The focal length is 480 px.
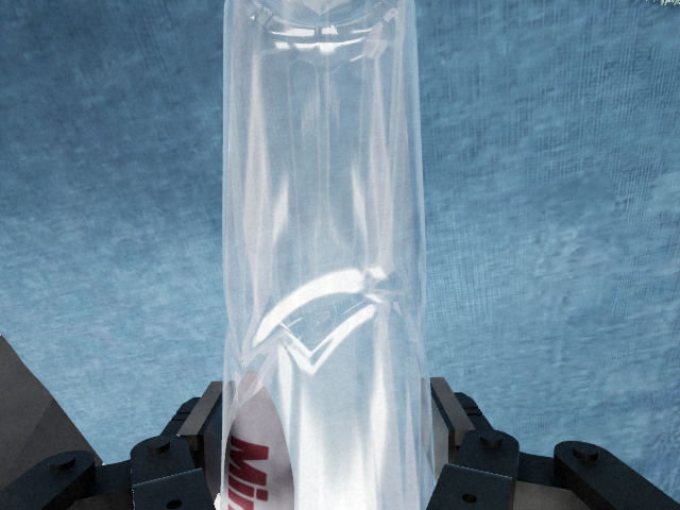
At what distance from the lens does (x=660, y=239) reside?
0.29 m

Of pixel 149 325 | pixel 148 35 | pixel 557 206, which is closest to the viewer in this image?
pixel 148 35

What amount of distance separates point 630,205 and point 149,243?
287 mm

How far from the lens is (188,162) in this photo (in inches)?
10.24

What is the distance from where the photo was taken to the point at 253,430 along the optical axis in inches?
4.60

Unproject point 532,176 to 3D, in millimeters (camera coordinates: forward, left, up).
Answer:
(269, -109, 44)

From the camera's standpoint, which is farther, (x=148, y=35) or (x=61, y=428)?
(x=61, y=428)

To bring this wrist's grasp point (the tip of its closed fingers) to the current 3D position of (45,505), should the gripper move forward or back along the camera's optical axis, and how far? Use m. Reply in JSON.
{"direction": "back", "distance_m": 0.063}

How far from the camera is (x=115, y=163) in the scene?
0.26m

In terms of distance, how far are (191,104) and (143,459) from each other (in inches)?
7.41

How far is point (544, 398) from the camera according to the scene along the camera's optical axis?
37.3 cm

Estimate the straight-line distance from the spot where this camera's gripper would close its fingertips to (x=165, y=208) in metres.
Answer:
0.18

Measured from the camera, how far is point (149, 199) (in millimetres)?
272

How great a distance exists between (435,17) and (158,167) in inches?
6.35

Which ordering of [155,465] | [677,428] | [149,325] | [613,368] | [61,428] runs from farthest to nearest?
[61,428] → [677,428] → [613,368] → [149,325] → [155,465]

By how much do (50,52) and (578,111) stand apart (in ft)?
0.87

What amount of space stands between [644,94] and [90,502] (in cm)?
28.7

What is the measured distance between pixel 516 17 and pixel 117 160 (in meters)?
0.21

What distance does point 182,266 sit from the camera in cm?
29.9

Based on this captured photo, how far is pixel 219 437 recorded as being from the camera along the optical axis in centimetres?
13.0

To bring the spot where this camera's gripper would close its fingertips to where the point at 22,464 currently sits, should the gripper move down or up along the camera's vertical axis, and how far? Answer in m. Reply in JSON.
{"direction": "down", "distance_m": 0.170}

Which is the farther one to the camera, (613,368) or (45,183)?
(613,368)

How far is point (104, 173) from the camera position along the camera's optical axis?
263 millimetres

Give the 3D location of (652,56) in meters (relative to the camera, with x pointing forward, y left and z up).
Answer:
(0.235, -0.154, 0.097)

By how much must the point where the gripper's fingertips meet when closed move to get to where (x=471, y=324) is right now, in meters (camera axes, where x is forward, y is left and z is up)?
(0.178, -0.094, 0.001)

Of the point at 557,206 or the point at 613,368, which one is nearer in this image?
the point at 557,206

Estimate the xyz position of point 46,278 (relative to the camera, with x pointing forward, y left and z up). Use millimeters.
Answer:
(301, 185, -15)
